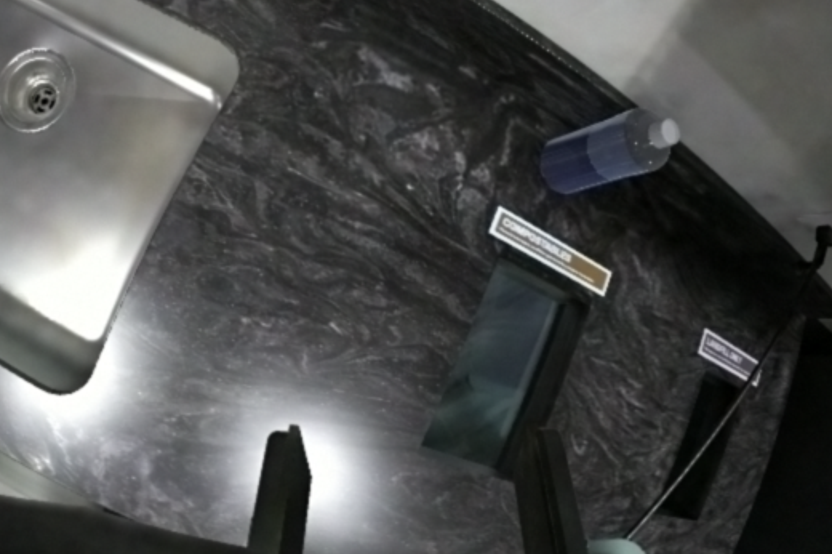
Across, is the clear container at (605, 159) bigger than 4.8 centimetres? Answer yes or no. yes
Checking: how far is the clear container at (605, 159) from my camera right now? Roughly 49.3 centimetres.
